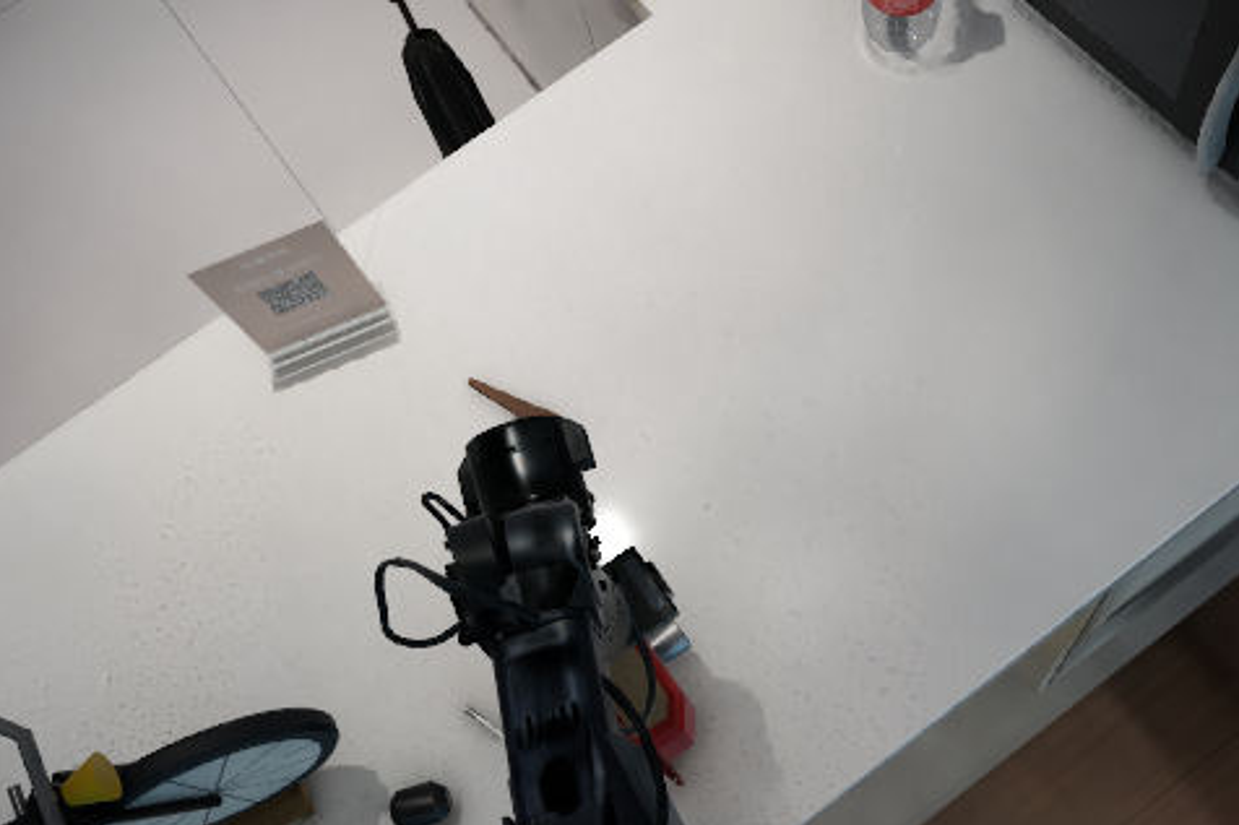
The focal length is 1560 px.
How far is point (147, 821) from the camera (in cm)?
102.7
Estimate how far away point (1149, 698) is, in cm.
195.7
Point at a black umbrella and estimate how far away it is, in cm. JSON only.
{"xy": [459, 102], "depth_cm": 180.6}
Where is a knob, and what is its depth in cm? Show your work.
Location: (438, 802)
Edges: (390, 815), (452, 797)
Apparent size = sqrt((452 - 390)^2 + (815 - 797)^2) = 65 px
Real size: about 4.4 cm
Distance from the camera = focal length * real size / apparent size = 1560 * 4.4 / 65 = 105.6 cm
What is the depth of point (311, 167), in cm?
226.7
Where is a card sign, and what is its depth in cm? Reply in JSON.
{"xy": [321, 316], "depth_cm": 121.7}
